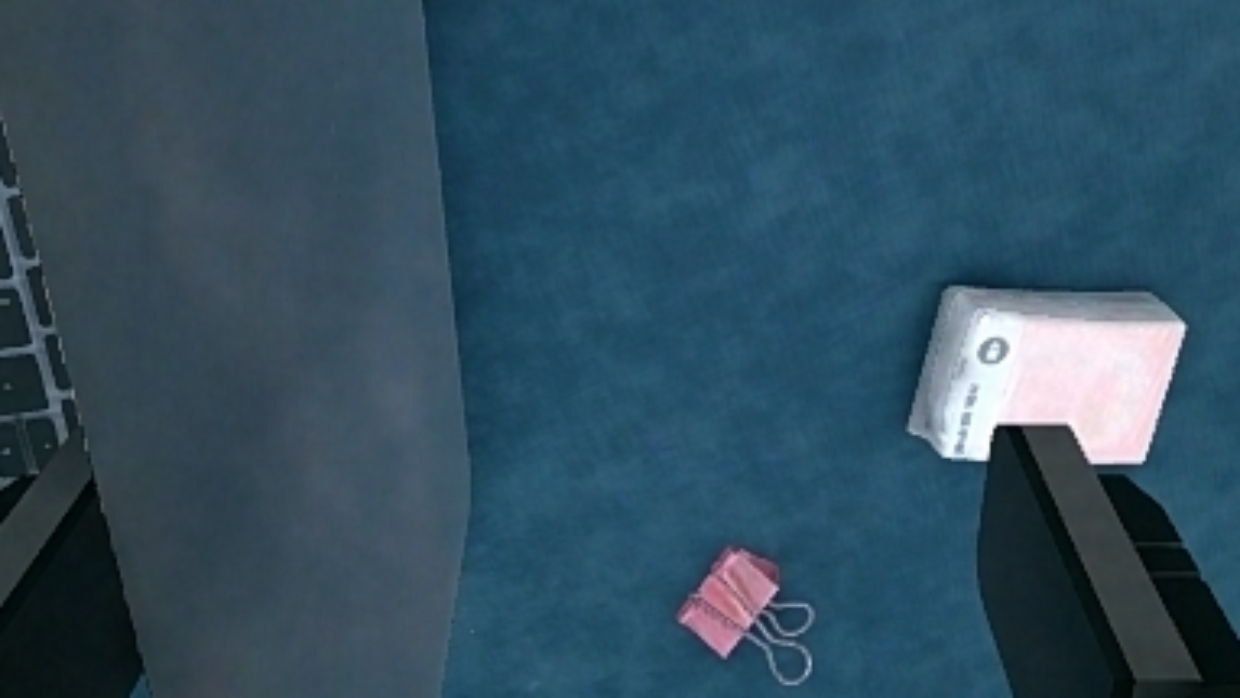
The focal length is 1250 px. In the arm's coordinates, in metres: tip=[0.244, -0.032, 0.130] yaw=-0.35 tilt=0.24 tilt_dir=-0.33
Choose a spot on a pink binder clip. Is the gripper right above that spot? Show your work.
Pink binder clip: at (735, 611)
Spot straight below the gripper: (439, 6)
Error right in the picture ≈ 0.079 m
Error up in the picture ≈ -0.204 m
Picture right, in the arm's axes = (cos(yaw), sin(yaw)) = (cos(-0.35), sin(-0.35)) = (0.939, -0.343)
Picture up, in the arm's axes = (-sin(yaw), cos(yaw)) = (0.343, 0.939)
Move = error right × picture right + error up × picture up = 0.079 × (0.939, -0.343) + (-0.204) × (0.343, 0.939) = (0.004, -0.219) m
Target = tip + move = (0.244, -0.032) + (0.004, -0.219) = (0.248, -0.251) m
Distance to move = √(0.004² + (-0.219)²) = 0.219 m
Lined up (within 0.02 m)? 0.219 ≥ 0.02, so no
